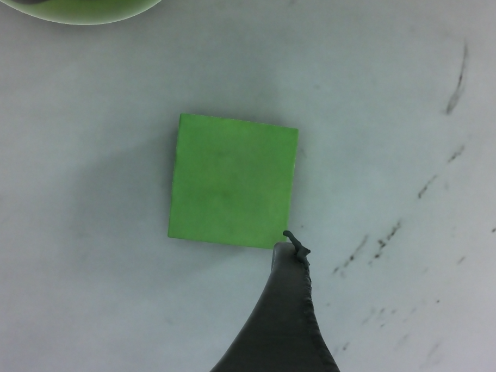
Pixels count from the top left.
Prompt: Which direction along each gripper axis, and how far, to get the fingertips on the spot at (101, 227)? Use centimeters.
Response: Left by 9.2 cm, down by 1.8 cm and forward by 5.5 cm

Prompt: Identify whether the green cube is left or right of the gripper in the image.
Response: Left

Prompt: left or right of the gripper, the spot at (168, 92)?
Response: Left

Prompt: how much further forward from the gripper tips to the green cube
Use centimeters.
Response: About 3.0 cm

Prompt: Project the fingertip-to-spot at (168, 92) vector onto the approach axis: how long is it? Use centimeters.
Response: About 7.2 cm

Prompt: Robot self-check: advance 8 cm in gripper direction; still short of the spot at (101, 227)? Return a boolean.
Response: False

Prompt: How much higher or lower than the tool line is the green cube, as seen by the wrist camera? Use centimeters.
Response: Up by 0.9 cm

